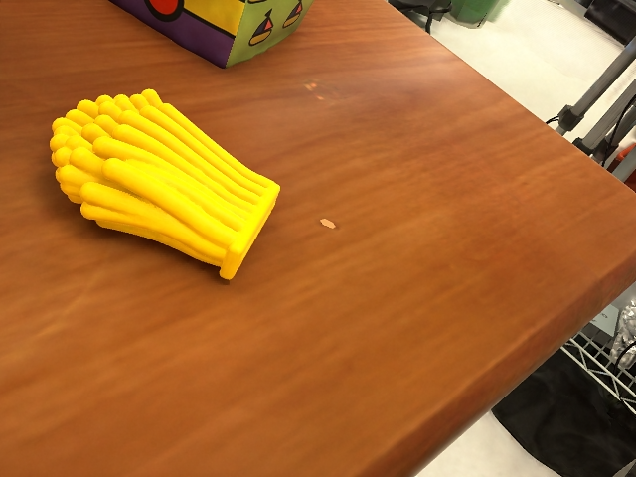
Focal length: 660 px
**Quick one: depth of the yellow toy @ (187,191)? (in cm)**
approx. 18.5 centimeters

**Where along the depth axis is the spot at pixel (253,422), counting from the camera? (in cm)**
approx. 16.4 centimeters

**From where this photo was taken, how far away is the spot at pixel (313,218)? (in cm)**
approx. 22.9 centimeters

